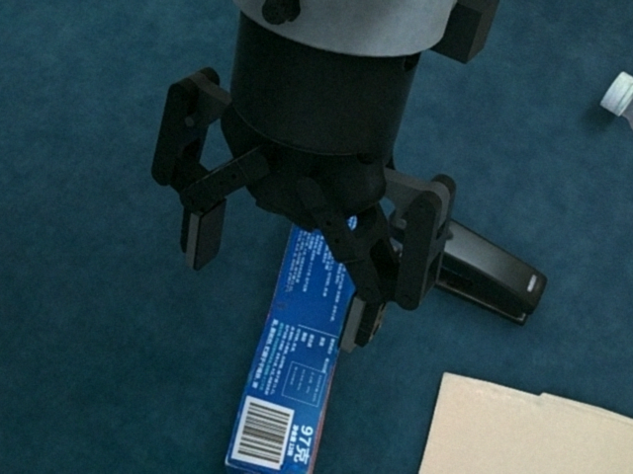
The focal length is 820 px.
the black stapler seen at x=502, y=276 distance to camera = 54 centimetres
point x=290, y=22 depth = 29 centimetres
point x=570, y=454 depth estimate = 52 centimetres
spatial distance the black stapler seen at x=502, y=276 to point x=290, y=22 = 31 centimetres
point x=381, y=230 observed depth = 38 centimetres
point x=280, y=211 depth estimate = 38 centimetres
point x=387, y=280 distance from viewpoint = 37 centimetres
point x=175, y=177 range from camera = 41 centimetres
